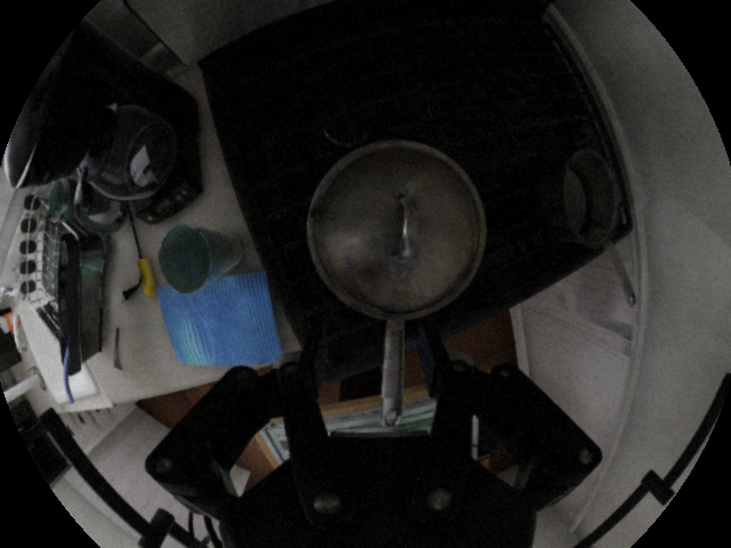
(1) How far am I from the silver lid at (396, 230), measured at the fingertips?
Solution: Around 14.7 cm
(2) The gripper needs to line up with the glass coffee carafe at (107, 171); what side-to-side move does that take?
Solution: 34.4 cm to the left
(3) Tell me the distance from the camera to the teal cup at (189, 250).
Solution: Around 32.7 cm
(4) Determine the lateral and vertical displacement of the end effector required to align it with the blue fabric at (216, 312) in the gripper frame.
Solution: 24.4 cm to the left, 10.5 cm down
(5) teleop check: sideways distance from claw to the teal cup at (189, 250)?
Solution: 26.5 cm to the left
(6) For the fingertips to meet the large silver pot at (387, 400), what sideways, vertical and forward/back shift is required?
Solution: 2.3 cm to the right, 16.3 cm down, 10.0 cm forward
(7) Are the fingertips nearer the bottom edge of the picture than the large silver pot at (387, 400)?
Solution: No
